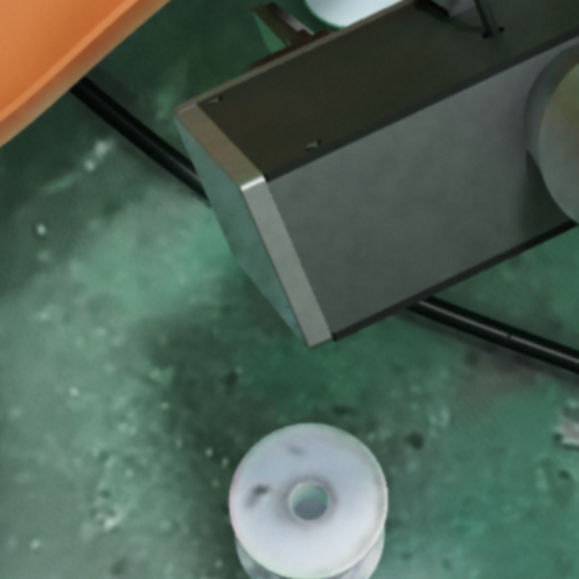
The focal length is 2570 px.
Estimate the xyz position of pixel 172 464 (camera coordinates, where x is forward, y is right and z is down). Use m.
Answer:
(0.730, -0.033, 0.050)

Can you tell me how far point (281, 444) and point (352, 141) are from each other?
138 millimetres

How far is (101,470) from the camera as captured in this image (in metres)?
0.730

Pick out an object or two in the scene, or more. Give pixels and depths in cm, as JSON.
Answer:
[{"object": "black cord", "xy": [489, 333], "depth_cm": 73.3}, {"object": "white spool", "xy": [277, 500], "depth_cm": 67.1}]

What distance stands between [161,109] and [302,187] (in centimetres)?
20.6

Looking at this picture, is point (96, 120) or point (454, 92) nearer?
point (454, 92)

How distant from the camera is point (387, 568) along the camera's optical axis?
2.363 feet

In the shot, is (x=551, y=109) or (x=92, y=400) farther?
(x=92, y=400)

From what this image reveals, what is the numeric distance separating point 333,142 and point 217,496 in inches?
7.64

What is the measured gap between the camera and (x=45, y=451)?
732 mm

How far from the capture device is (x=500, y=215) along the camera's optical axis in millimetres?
572

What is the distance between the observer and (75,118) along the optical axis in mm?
759

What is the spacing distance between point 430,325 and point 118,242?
0.094 metres

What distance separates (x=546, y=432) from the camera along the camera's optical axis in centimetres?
73.0

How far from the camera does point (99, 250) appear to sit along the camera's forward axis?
0.747 meters

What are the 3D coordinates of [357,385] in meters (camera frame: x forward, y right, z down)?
(0.735, 0.019, 0.027)

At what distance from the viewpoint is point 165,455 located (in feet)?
2.396

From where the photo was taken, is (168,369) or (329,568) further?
(168,369)
